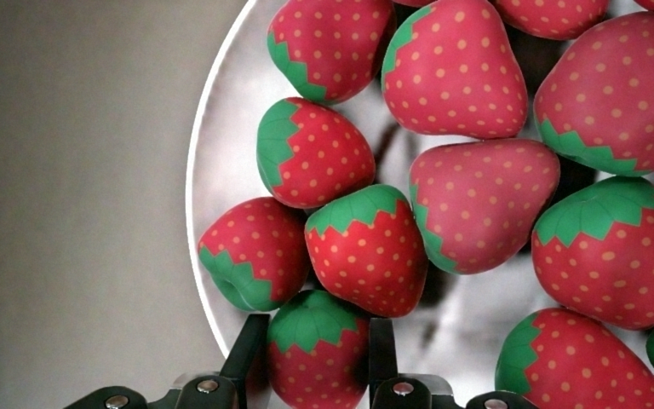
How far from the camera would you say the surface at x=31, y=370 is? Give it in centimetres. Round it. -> 23 centimetres
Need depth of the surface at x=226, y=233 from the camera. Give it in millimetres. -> 149 millimetres
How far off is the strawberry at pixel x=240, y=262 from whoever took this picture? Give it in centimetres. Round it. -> 15 centimetres
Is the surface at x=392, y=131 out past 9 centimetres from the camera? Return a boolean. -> true
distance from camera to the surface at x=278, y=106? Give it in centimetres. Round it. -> 15 centimetres
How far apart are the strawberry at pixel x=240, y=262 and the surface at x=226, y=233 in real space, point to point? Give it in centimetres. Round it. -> 1 centimetre
